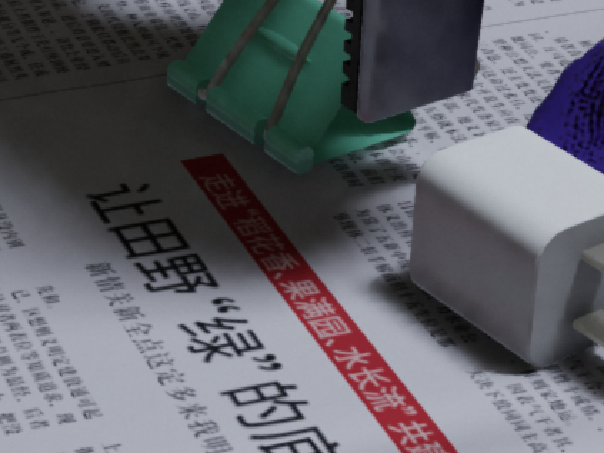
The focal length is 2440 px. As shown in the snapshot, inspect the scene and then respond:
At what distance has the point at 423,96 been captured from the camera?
1.372 ft

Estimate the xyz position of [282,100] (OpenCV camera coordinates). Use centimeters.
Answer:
(-0.4, -2.3, 43.9)

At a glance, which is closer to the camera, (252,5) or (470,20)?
(470,20)

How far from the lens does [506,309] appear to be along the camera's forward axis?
381mm

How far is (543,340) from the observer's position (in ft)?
1.248

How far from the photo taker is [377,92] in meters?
0.411

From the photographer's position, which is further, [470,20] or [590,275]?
[470,20]

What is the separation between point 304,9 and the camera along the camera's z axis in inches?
17.56

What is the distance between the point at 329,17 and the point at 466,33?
3.4 centimetres

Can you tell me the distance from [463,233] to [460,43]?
0.152 ft

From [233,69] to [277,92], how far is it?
13mm

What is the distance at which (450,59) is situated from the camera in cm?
41.8

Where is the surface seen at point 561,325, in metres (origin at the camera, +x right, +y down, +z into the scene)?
(0.041, 0.015, 0.382)

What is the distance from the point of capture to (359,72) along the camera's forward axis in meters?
0.411

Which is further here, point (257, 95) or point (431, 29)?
point (257, 95)

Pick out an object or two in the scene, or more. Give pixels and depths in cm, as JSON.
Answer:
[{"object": "white charger plug", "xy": [499, 215], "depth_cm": 37.7}, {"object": "green binder clip", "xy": [299, 109], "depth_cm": 43.8}]

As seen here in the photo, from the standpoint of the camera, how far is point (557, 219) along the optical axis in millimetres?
373
